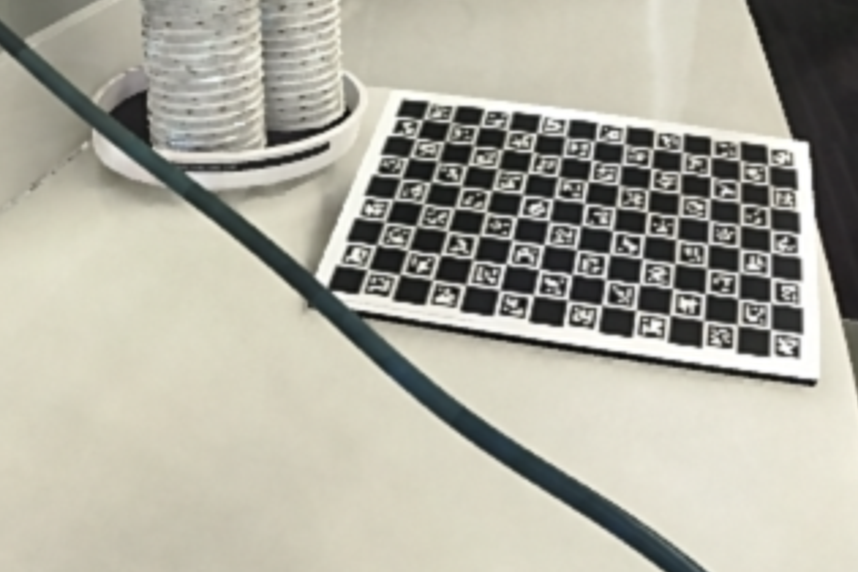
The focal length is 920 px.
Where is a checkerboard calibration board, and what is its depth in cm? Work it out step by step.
Position in the image: (450, 257)
Opposite edges: (348, 198), (816, 265)
Size in pixels = sqrt((816 - 348)^2 + (265 - 198)^2) = 473 px
Real size ≈ 29.8 cm
Distance from the camera = focal length * real size / size in pixels = 920 * 29.8 / 473 = 58.0 cm
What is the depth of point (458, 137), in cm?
61.9
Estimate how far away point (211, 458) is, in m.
0.43
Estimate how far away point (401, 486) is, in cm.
41.4
